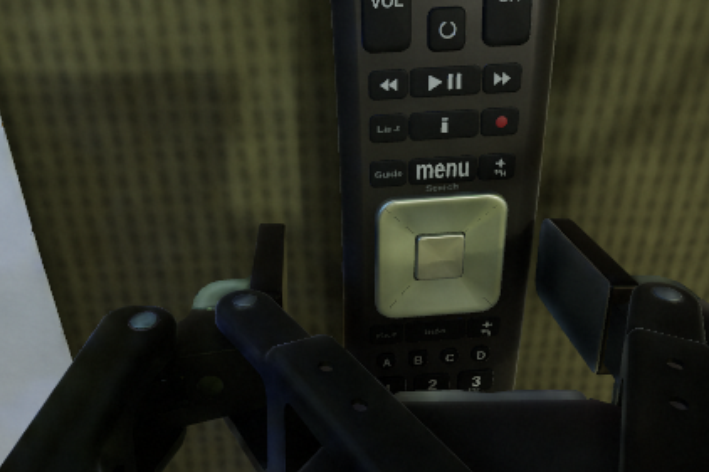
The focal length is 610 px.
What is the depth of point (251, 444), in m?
0.11
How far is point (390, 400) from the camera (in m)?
0.09
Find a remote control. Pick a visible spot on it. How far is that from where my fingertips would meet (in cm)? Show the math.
Where the fingertips would meet: at (408, 243), depth ≈ 17.0 cm
Remote control: at (449, 2), depth ≈ 13.9 cm
Ahead = object depth - fingertip depth = 13.9 - 17.0 = -3.1 cm
Right of the fingertips ≈ 0.4 cm
Down from the fingertips ≈ -5.8 cm
Distance = sqrt(ahead^2 + right^2 + down^2) = sqrt((-3.1)^2 + 0.4^2 + (-5.8)^2) = 6.6 cm
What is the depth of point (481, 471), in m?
0.08
